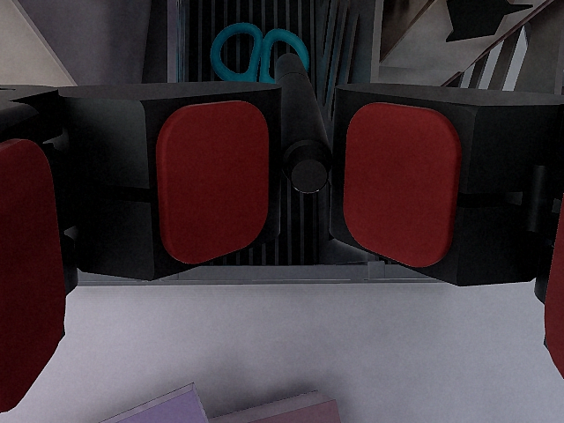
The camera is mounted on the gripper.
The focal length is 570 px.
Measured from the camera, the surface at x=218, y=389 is 30.0 cm away.
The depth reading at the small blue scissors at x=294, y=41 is 31.2 cm.
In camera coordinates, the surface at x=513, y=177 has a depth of 11.3 cm.
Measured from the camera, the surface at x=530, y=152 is 11.2 cm away.
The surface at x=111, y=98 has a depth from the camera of 11.1 cm.
